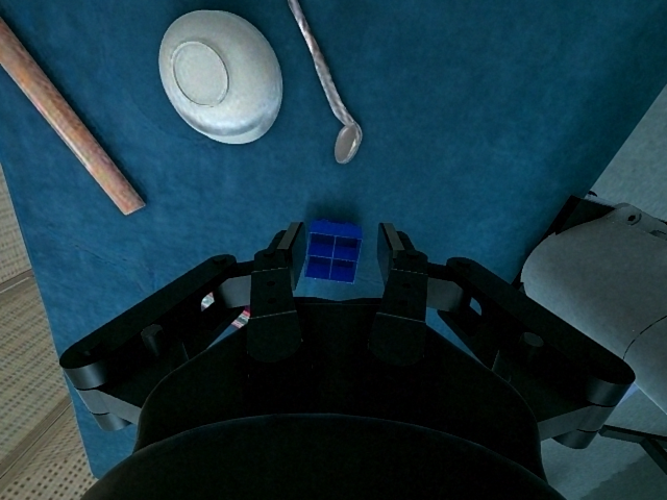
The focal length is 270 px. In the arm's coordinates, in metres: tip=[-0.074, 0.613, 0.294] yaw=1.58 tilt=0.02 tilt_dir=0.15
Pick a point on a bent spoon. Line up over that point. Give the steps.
Bent spoon: pixel (352, 130)
Where the gripper would land: (343, 168)
Offset right in the image: about 0.010 m
Offset up in the image: about 0.042 m
Image right, in the arm's axes = (cos(yaw), sin(yaw)) = (cos(1.58), sin(1.58)) = (-0.009, 1.000)
Image up, in the arm's axes = (-sin(yaw), cos(yaw)) = (-1.000, -0.009)
Move = offset right * image right + offset up * image up = 0.010 * (-0.009, 1.000) + 0.042 * (-1.000, -0.009) = (-0.042, 0.010) m
Target = tip + move = (-0.074, 0.613) + (-0.042, 0.010) = (-0.116, 0.623) m
Length of the move = sqrt((-0.042)^2 + 0.010^2) = 0.043 m
Lined up already (within 0.02 m)? 0.043 >= 0.02, so no
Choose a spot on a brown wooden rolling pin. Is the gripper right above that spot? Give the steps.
Brown wooden rolling pin: pixel (41, 88)
Where the gripper would land: (343, 168)
Offset right in the image: about -0.317 m
Offset up in the image: about 0.086 m
Image right, in the arm's axes = (cos(yaw), sin(yaw)) = (cos(1.58), sin(1.58)) = (-0.009, 1.000)
Image up, in the arm's axes = (-sin(yaw), cos(yaw)) = (-1.000, -0.009)
Move = offset right * image right + offset up * image up = -0.317 * (-0.009, 1.000) + 0.086 * (-1.000, -0.009) = (-0.083, -0.318) m
Target = tip + move = (-0.074, 0.613) + (-0.083, -0.318) = (-0.157, 0.295) m
Length of the move = sqrt((-0.083)^2 + (-0.318)^2) = 0.329 m
Lined up (within 0.02 m)? 0.329 >= 0.02, so no
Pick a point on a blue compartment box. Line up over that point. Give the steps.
Blue compartment box: pixel (330, 247)
Where the gripper would land: (343, 168)
Offset right in the image: about -0.015 m
Offset up in the image: about -0.096 m
Image right, in the arm's axes = (cos(yaw), sin(yaw)) = (cos(1.58), sin(1.58)) = (-0.009, 1.000)
Image up, in the arm's axes = (-sin(yaw), cos(yaw)) = (-1.000, -0.009)
Move = offset right * image right + offset up * image up = -0.015 * (-0.009, 1.000) + (-0.096) * (-1.000, -0.009) = (0.096, -0.014) m
Target = tip + move = (-0.074, 0.613) + (0.096, -0.014) = (0.022, 0.599) m
Length of the move = sqrt(0.096^2 + (-0.014)^2) = 0.097 m
Lined up already (within 0.02 m)? 0.097 >= 0.02, so no
